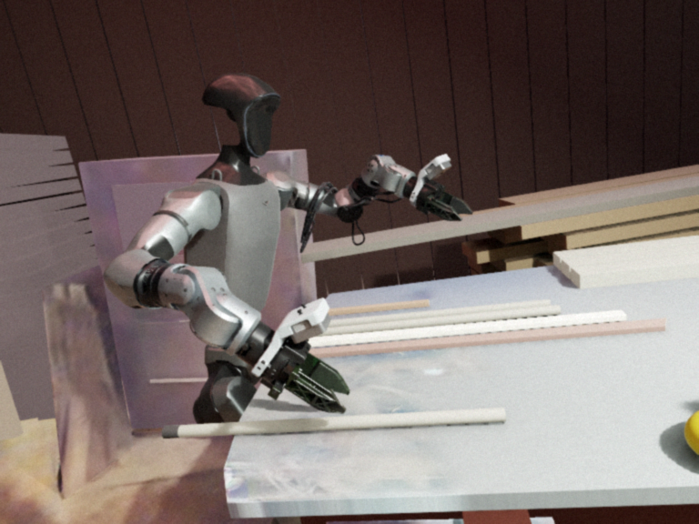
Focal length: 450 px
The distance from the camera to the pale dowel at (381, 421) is 53.7 cm.
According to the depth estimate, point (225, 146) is 86.5 cm from the camera.
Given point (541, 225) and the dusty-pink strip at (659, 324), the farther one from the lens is point (541, 225).
